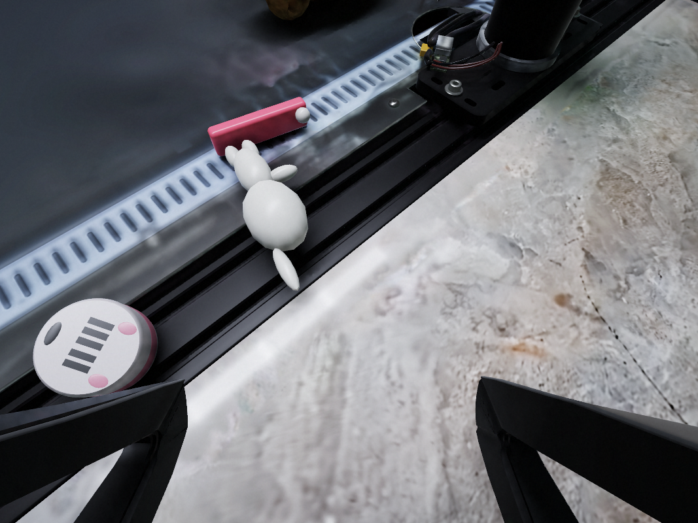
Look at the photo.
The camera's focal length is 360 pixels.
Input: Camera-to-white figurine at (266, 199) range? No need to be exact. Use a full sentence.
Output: The distance between the lens and the white figurine at (266, 199) is 20 centimeters.
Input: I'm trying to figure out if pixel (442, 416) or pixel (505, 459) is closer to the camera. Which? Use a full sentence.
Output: Of pixel (442, 416) and pixel (505, 459), the camera is closer to pixel (505, 459).
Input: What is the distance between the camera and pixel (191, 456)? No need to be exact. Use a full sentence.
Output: Pixel (191, 456) appears at a camera distance of 17 centimeters.
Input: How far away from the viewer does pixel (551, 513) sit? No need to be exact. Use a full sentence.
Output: The distance between the lens and pixel (551, 513) is 7 centimeters.
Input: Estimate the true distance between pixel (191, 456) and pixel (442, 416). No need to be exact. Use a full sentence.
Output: Measured point to point, pixel (191, 456) and pixel (442, 416) are 13 centimeters apart.
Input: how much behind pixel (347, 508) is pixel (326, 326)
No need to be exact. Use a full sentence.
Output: The depth of pixel (326, 326) exceeds that of pixel (347, 508) by 4 centimeters.
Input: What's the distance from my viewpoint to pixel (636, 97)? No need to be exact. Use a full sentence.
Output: The range from the camera to pixel (636, 97) is 31 centimeters.
